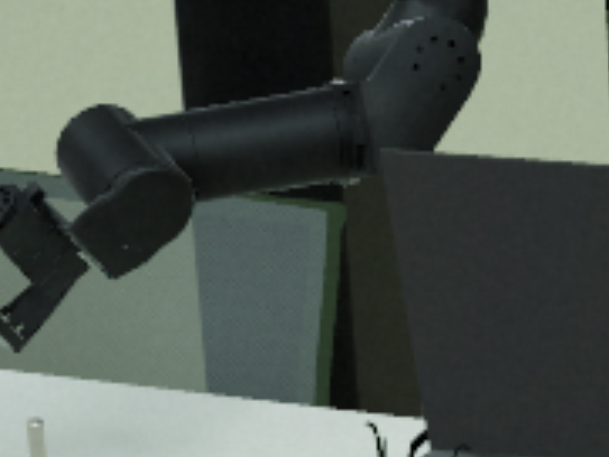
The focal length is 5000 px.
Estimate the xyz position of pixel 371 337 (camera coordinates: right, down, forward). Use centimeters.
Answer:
(6.0, 9.8, 448.2)

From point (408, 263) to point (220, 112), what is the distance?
1.832 feet

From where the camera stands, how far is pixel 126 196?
3.862 meters

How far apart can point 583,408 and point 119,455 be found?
65.3 cm

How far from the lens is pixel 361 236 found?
4442 millimetres

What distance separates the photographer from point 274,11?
14.252ft

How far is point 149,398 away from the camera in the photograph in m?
4.092

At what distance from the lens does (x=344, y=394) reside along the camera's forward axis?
4.457m

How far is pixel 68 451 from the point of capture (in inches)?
157.42

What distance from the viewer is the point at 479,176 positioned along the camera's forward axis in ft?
11.015

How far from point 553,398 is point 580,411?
21 mm

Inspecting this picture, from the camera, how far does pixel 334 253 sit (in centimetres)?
408.9

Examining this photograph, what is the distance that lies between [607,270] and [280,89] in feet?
3.430

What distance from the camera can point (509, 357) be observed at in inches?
135.05

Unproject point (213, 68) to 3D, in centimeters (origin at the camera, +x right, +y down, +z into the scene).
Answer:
(-8.0, -14.0, 439.0)

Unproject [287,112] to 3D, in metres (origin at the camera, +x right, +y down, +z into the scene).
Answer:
(-0.013, -0.092, 3.957)
